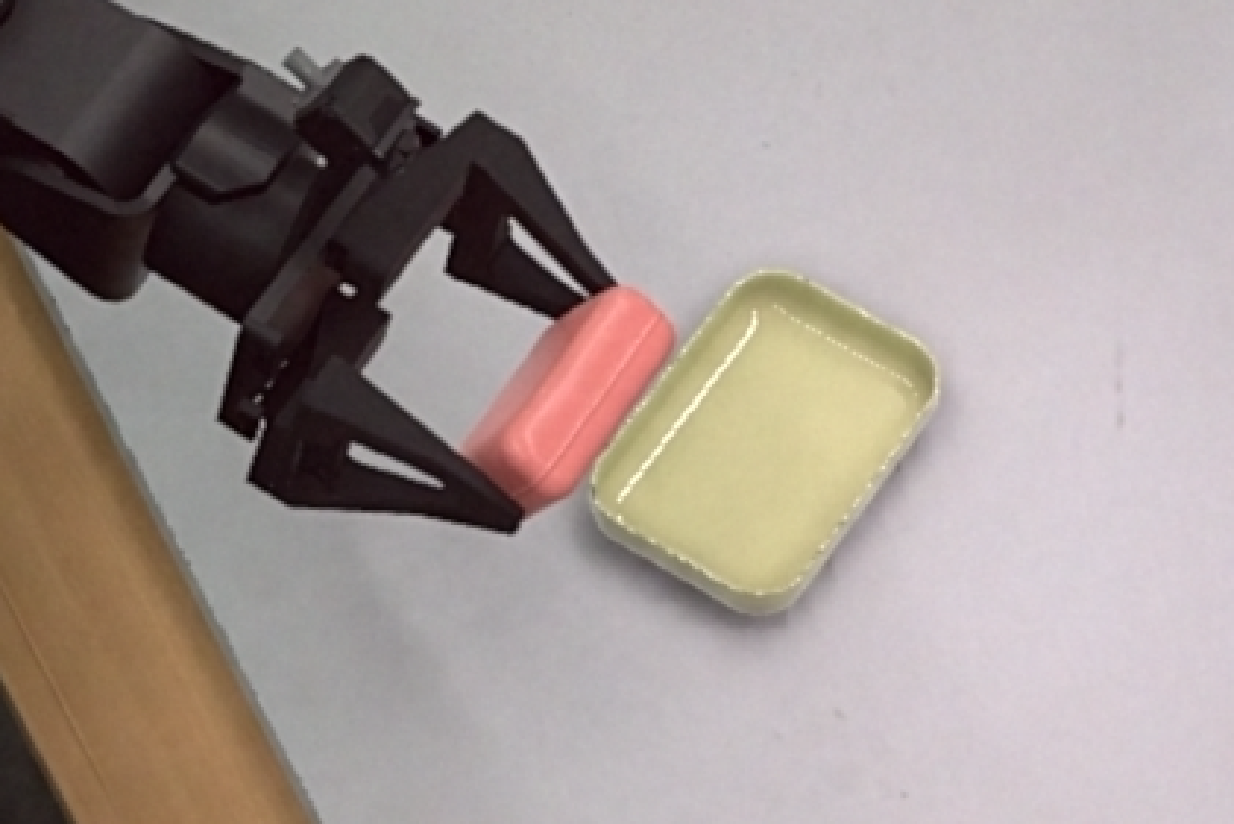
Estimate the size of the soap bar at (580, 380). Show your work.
True size ≈ 7.7 cm
Opposite edges: (501, 489), (642, 296)
Size in pixels = √((642 - 501)² + (489 - 296)²) = 239 px
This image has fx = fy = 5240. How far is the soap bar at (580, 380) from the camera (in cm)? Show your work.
Depth = focal length × true size / size in pixels = 5240 × 7.7 / 239 = 168.8 cm
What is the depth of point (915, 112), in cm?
191.4
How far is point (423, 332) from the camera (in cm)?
184.8
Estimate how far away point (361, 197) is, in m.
1.636
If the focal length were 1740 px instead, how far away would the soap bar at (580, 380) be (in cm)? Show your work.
Depth = focal length × true size / size in pixels = 1740 × 7.7 / 239 = 56.1 cm
